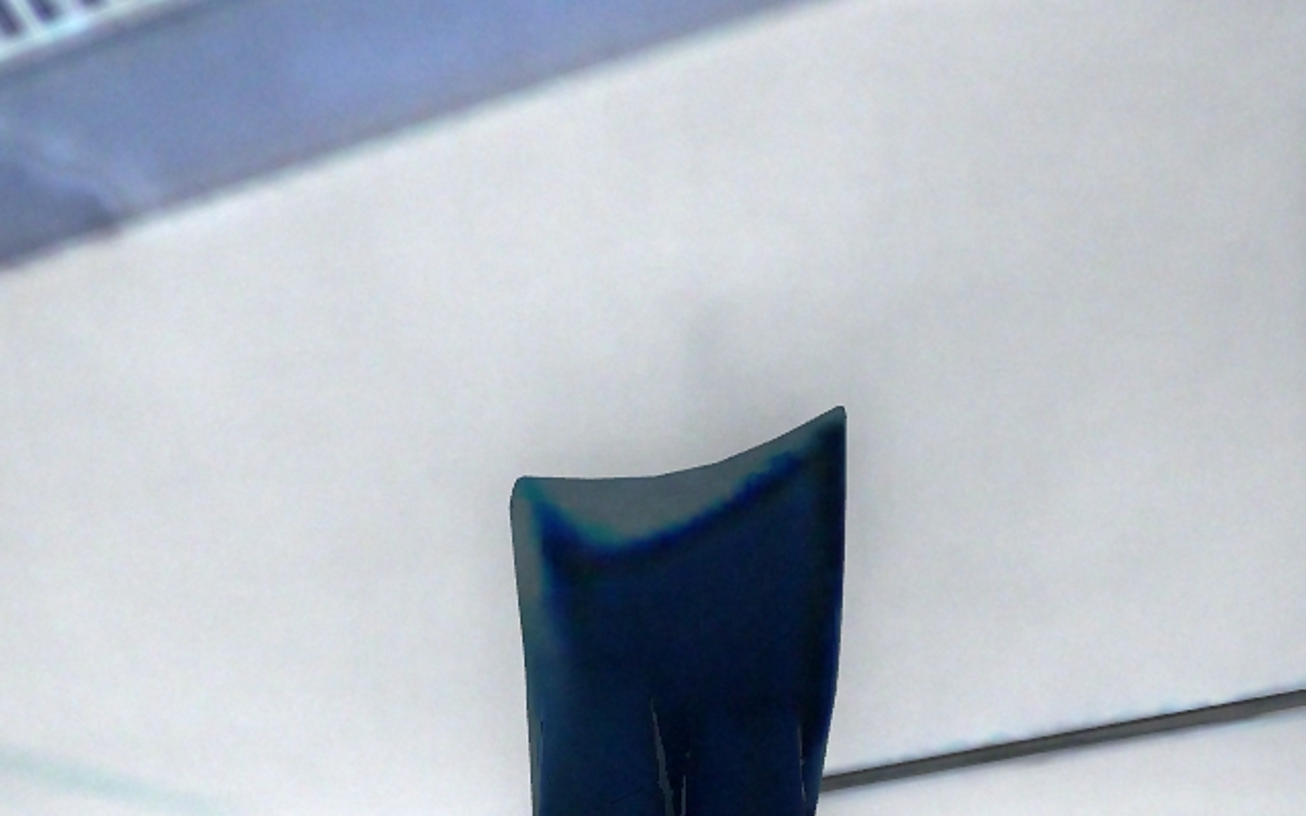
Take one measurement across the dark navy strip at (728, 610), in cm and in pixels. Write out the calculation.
Actual span ≈ 2.2 cm
Opposite edges: (518, 610), (842, 610)
Span in the image = 842 - 518 = 324 px
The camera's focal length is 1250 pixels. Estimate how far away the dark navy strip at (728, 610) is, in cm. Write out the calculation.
Distance = focal length · actual span / span in the image = 1250 · 2.2 / 324 = 8.5 cm
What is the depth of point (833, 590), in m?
0.09
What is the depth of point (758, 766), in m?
0.09
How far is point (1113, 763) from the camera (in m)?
0.13
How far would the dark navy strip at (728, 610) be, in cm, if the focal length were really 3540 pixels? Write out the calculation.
Distance = focal length · actual span / span in the image = 3540 · 2.2 / 324 = 24.0 cm
